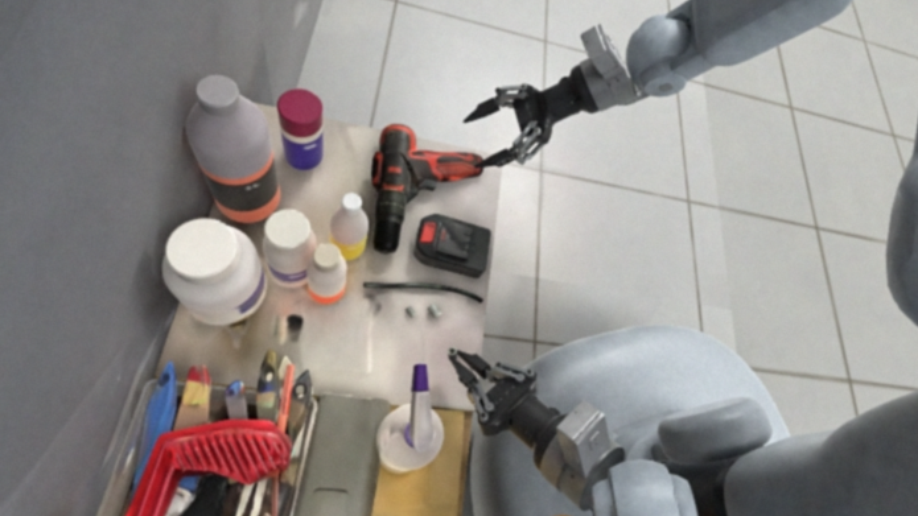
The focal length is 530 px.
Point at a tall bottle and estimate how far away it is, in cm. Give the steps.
Position in the image: (239, 162)
Edges: (198, 163), (269, 132)
Span in pixels = sqrt((269 - 198)**2 + (163 - 132)**2) = 77 px
Physical span ~ 8.7 cm
Depth = focal length * physical span / span in pixels = 530 * 8.7 / 77 = 59.9 cm
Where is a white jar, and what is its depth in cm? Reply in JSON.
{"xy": [233, 281], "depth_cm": 59.8}
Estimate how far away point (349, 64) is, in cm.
126.6
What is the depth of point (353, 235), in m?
0.693
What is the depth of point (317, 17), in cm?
129.2
